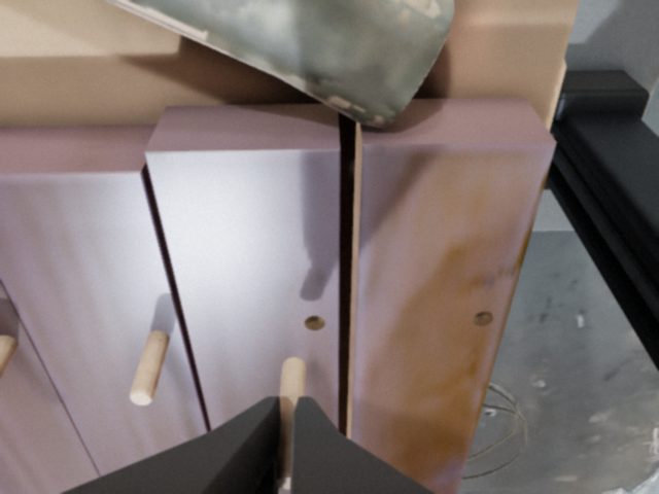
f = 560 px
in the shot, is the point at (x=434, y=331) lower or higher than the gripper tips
Higher
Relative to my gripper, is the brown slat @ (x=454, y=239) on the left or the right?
Right
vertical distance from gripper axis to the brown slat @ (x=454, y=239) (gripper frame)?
Up: 3.6 centimetres
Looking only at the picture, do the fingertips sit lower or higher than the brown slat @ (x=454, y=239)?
Lower
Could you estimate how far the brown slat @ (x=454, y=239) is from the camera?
12.8 centimetres
